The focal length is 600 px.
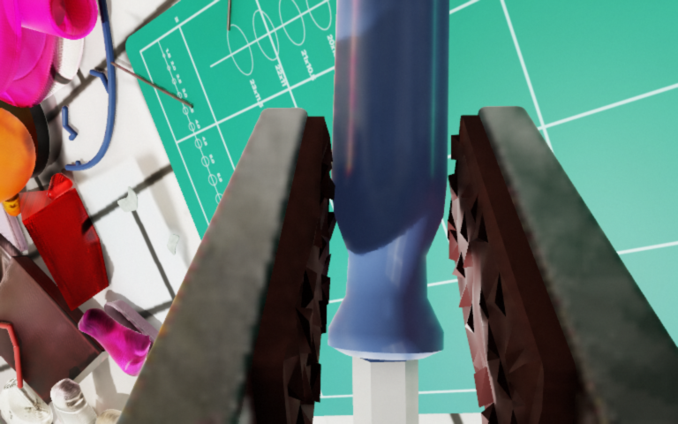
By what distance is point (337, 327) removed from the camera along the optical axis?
6.9 cm

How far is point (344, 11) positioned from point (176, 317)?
0.162 feet

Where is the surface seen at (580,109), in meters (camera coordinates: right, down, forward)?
(0.082, -0.035, 0.203)

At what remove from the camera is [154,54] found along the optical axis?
1.004 ft

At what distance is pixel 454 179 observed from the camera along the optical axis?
0.070 meters

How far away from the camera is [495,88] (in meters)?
0.217

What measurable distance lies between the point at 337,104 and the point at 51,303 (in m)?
0.388

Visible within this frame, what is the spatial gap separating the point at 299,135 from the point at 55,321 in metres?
0.400

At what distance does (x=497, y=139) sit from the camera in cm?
6.2

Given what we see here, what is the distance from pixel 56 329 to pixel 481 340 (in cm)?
41.6

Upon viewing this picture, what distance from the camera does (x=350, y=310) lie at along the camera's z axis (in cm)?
6.9

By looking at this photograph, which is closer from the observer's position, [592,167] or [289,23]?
[592,167]

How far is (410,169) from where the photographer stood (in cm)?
6.8

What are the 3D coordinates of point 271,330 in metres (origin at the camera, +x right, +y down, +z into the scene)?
(-0.004, 0.008, 0.040)

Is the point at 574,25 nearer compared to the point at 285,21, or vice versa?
the point at 574,25

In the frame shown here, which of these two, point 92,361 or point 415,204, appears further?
point 92,361

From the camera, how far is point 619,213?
0.206 metres
